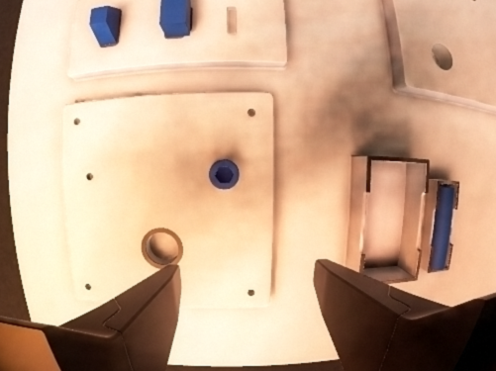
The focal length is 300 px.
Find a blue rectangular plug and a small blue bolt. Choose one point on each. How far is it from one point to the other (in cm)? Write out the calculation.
Blue rectangular plug: at (180, 20), depth ~ 11.5 cm
Small blue bolt: at (220, 176), depth ~ 12.7 cm
Offset in the image plane ~ 7.3 cm
Depth offset = 12.7 - 11.5 = 1.2 cm
Distance = sqrt(offset in the image plane**2 + depth offset**2) = sqrt(7.3**2 + 1.2**2) = 7.4 cm
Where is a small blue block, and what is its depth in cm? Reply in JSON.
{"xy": [109, 23], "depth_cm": 11.8}
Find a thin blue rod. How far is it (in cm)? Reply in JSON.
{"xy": [440, 243], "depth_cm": 13.9}
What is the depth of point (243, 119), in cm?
13.7
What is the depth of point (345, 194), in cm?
15.0
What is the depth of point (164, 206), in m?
0.14
